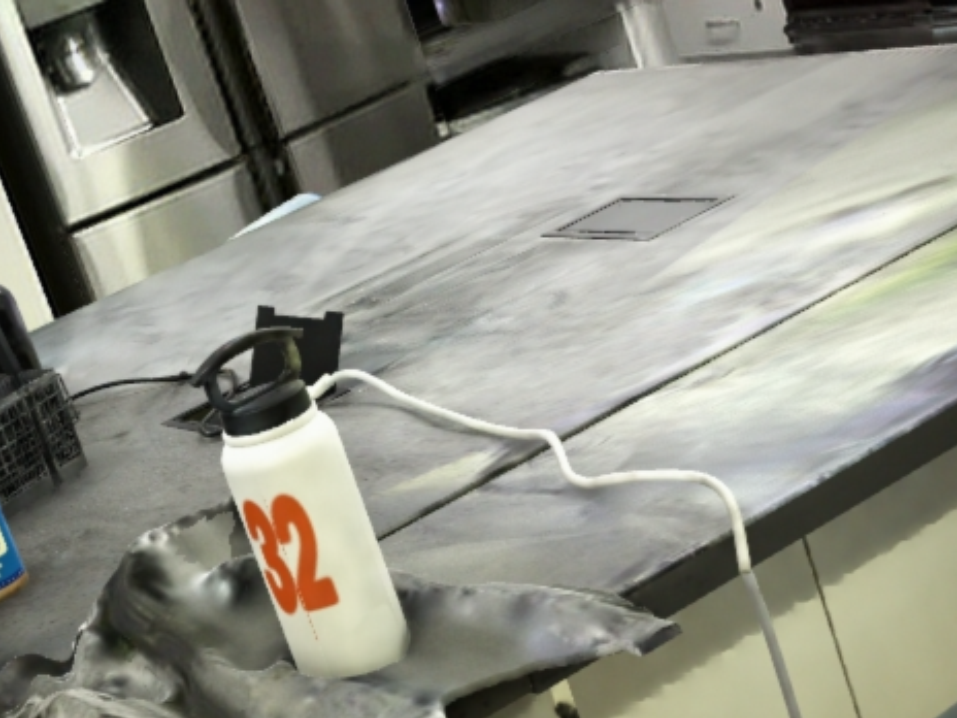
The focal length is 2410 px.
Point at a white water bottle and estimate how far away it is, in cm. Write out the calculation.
Position in the image: (306, 537)
Opposite edges: (260, 565), (371, 525)
Span in the image = √((371 - 260)² + (565 - 525)²) = 118 px
Physical span ≈ 8.9 cm
Depth = focal length × physical span / span in the image = 2410 × 8.9 / 118 = 181.8 cm
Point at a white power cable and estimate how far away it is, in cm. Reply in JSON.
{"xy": [496, 430], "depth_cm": 230.2}
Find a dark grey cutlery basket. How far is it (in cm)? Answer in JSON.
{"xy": [15, 419], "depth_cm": 262.5}
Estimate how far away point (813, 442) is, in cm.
201.3
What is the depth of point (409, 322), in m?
2.833
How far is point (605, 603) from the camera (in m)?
1.779
